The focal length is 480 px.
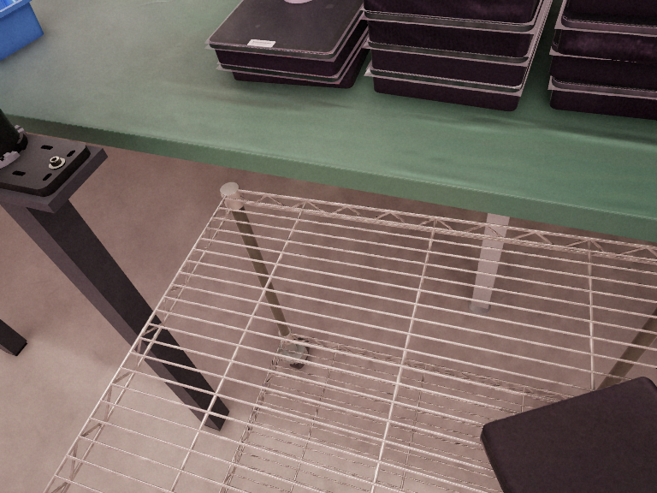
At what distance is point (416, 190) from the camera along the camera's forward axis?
0.454m

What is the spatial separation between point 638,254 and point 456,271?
456mm

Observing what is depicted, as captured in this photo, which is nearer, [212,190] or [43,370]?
[43,370]

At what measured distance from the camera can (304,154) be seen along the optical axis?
48.9cm

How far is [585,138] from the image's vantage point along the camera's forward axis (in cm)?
44.5

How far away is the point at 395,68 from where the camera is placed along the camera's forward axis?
0.495 metres

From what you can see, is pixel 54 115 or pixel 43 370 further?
pixel 43 370

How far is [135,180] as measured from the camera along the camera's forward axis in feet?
5.464

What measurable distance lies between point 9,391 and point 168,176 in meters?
0.796

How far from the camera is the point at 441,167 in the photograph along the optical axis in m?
0.450

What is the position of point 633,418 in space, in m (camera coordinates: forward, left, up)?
(0.403, -0.256, -0.145)

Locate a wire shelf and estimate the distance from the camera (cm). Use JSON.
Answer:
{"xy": [645, 338], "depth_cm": 65.0}

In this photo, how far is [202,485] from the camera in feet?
3.254

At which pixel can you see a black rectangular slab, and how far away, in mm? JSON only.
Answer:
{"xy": [368, 15], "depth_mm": 460}

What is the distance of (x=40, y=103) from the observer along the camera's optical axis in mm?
622

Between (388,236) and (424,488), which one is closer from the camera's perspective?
(424,488)

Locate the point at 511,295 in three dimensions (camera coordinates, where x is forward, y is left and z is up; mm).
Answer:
(1187, -452, -122)

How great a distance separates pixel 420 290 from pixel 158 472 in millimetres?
796

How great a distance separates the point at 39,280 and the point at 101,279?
3.139 feet
